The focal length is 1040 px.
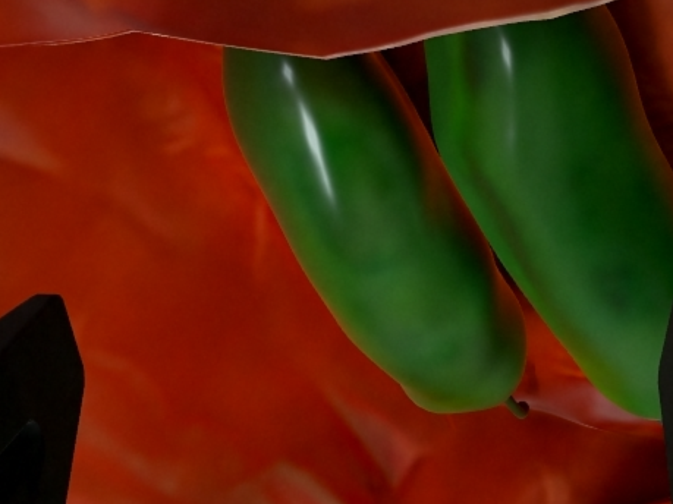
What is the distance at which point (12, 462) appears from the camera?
0.114 metres

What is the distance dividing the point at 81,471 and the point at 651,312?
123 millimetres

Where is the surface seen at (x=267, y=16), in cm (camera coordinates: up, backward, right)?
(2.7, -12.1, -0.8)

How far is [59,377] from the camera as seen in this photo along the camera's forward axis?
0.392ft

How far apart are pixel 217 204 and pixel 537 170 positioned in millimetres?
98

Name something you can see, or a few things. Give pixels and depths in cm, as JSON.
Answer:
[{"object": "green pepper", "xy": [314, 170], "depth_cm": 17.8}]

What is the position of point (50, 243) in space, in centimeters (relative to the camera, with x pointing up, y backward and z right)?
(0.1, -19.6, -5.2)

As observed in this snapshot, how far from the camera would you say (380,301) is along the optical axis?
0.201 metres

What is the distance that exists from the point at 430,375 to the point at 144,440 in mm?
67

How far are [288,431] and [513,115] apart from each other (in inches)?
5.74

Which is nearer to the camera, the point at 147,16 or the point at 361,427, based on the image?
the point at 147,16

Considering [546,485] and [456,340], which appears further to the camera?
[546,485]

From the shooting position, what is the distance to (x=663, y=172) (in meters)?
0.176

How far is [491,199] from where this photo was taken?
16.7cm

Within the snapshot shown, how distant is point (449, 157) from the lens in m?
0.171

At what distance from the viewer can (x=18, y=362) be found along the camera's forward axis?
10.7cm

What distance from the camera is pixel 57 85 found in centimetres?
17.6

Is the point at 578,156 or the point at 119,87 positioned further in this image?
the point at 119,87
